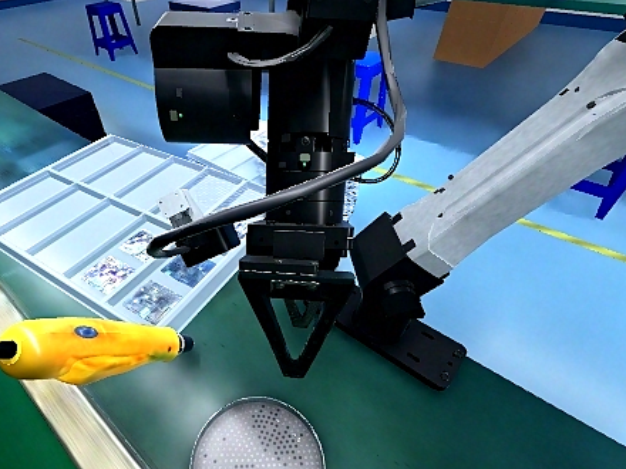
distance camera to the round metal screw tray at x=253, y=461: 29.2 cm
farthest of the circuit board at x=150, y=294 and the point at x=225, y=368: the circuit board at x=150, y=294
the point at x=177, y=408 depth (from camera): 32.8 cm
Euclidean the circuit board at x=150, y=294–the round metal screw tray at x=253, y=461: 26.6 cm
the point at x=612, y=139 distance to camera: 28.1 cm
nearer of the point at x=155, y=373 and the point at x=500, y=323: the point at x=155, y=373
real distance the point at x=414, y=259 to the point at x=500, y=323: 143.0 cm
